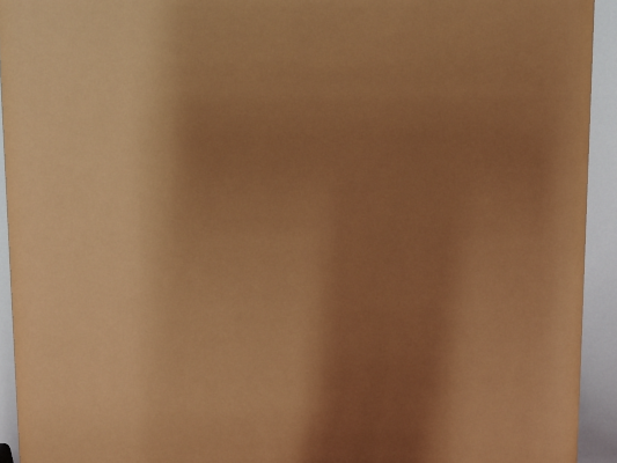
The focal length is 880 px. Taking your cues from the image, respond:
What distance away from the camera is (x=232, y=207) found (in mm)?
94

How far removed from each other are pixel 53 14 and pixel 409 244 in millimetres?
45

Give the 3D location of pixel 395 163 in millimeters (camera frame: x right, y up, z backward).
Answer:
(9, 7, -93)

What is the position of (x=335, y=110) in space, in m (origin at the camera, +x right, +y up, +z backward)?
(0.003, 0.013, -0.093)

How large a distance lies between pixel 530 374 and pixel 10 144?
6.1 centimetres

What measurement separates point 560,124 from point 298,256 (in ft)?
0.103

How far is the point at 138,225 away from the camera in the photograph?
3.72 inches

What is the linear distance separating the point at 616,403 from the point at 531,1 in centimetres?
9.7

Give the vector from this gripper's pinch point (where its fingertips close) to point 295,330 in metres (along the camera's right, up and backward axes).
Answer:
(-0.002, 0.022, 0.019)

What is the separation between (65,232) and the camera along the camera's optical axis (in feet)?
0.311

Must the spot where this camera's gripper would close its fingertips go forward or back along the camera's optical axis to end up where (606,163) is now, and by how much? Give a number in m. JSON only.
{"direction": "forward", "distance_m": 0.043}

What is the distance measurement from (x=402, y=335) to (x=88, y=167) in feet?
0.126

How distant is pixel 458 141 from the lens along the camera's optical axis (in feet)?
0.305

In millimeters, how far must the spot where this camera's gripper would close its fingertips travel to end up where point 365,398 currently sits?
23

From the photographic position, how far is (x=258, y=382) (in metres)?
0.097

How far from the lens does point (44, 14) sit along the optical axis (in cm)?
9.2

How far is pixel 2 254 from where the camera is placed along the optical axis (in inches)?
6.32

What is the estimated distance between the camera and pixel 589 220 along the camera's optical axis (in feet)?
0.520

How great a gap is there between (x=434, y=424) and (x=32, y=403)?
0.044 meters

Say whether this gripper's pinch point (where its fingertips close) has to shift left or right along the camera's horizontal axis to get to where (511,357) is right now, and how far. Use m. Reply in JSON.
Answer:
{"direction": "right", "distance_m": 0.021}

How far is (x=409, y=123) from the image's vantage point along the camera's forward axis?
9.3 cm

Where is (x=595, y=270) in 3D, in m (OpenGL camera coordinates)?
(0.052, -0.007, -0.160)
